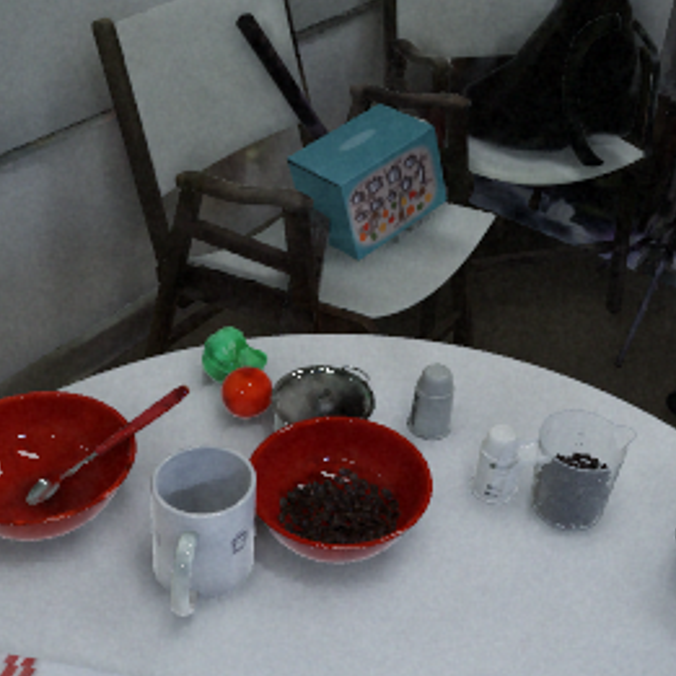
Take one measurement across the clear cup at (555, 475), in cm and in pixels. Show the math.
Physical span ≈ 10.7 cm
Endpoints: (538, 516), (583, 409)
Apparent span = sqrt((583 - 538)^2 + (516 - 409)^2) = 116 px
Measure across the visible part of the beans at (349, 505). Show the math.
Physical span ≈ 10.5 cm
Endpoints: (279, 505), (398, 505)
Apparent span = 398 - 279 = 119 px
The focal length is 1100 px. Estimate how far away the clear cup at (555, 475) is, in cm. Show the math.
Depth = focal length * physical span / apparent span = 1100 * 10.7 / 116 = 101.5 cm
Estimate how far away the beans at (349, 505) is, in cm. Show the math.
Depth = focal length * physical span / apparent span = 1100 * 10.5 / 119 = 97.1 cm
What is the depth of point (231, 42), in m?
1.996
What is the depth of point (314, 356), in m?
1.179
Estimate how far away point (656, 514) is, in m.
1.054
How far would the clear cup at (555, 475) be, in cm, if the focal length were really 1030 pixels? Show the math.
Depth = focal length * physical span / apparent span = 1030 * 10.7 / 116 = 95.0 cm
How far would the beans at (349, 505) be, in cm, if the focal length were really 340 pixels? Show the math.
Depth = focal length * physical span / apparent span = 340 * 10.5 / 119 = 30.0 cm
